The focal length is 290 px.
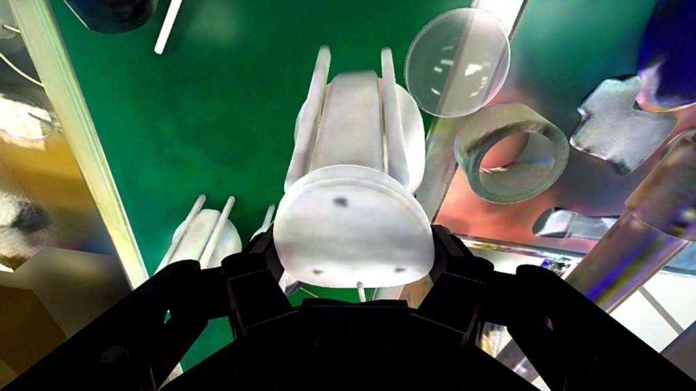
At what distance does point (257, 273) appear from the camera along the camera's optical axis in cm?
8.9

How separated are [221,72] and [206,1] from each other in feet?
0.23

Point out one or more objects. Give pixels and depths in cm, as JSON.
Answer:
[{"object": "clear round disc", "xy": [461, 85], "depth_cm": 28.5}, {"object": "grey flared strip", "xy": [583, 227], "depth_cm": 42.3}]

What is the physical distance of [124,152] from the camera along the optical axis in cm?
40.1

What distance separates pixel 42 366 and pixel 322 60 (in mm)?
187

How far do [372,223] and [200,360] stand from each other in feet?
2.73

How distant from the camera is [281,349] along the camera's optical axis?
57mm

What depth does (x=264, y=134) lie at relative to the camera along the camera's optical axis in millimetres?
374

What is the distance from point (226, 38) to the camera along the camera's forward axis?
0.31 meters

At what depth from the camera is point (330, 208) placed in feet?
0.36

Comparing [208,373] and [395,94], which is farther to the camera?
[395,94]

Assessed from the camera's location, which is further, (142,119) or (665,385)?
(142,119)

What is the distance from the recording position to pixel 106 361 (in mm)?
64

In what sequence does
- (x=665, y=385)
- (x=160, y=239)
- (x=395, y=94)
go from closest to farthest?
(x=665, y=385)
(x=395, y=94)
(x=160, y=239)

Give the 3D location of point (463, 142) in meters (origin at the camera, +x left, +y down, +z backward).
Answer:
(-0.132, -0.060, -0.332)

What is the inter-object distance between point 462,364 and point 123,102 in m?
0.45

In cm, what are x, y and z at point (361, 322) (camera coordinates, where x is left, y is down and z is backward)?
(-0.4, 3.3, -7.6)

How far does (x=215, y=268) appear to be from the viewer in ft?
0.37
